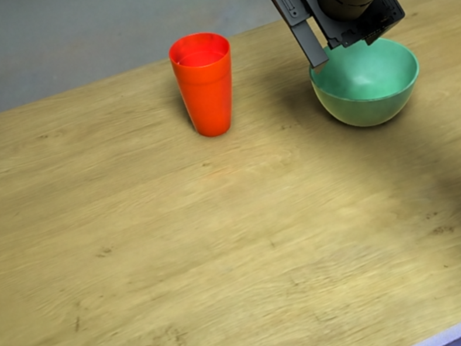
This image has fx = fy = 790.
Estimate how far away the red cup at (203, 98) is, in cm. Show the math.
Physical size ≈ 14.3 cm
Edges: (198, 33), (207, 136)
Size in the image = √((207 − 198)² + (136 − 33)²) = 103 px
Distance = focal length × physical size / size in the image = 790 × 14.3 / 103 = 109.7 cm
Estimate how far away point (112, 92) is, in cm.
121.1
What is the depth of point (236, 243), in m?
0.958
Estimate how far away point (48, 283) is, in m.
0.936
